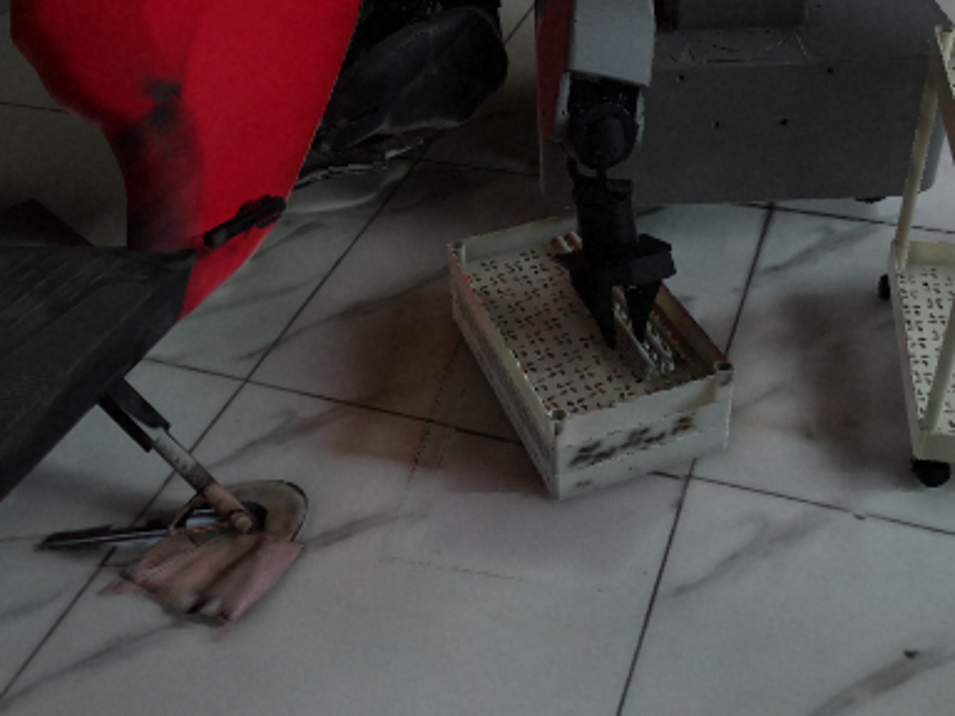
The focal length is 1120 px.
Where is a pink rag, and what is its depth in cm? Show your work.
Pixel: (244, 575)
Endpoints: (132, 582), (283, 572)
Size in the image = sqrt((283 - 132)**2 + (582 - 572)**2) = 151 px
Real size ~ 14.5 cm
Depth = focal length * real size / size in the image = 1120 * 14.5 / 151 = 107.5 cm
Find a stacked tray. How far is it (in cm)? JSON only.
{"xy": [722, 379], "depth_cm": 107.3}
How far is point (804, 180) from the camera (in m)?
1.378
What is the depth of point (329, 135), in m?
1.368
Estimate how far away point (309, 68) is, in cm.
119.5
